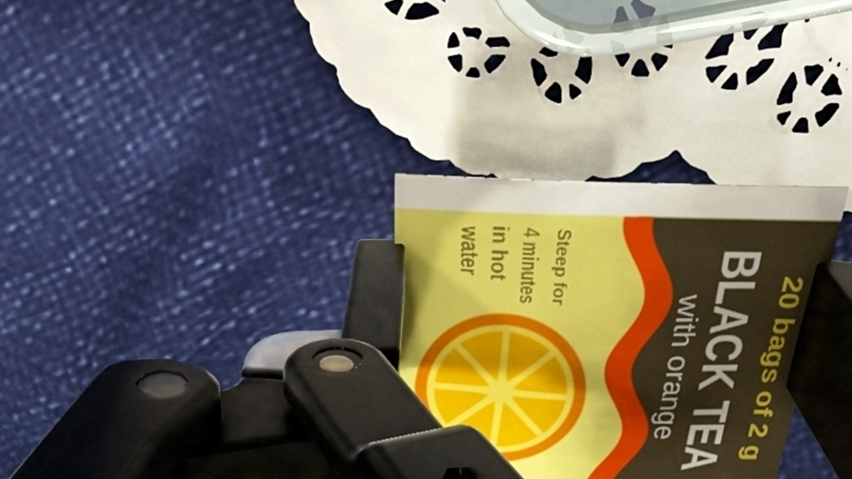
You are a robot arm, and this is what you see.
To get the tool pointing straight at the clear plastic container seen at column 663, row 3, which way do I go and by how much?
[A] right by 1 centimetre and down by 4 centimetres [B] right by 1 centimetre and up by 4 centimetres
Answer: B
What's the distance from my viewpoint to the clear plastic container?
[A] 11 centimetres [B] 5 centimetres [C] 7 centimetres [D] 17 centimetres
Answer: D
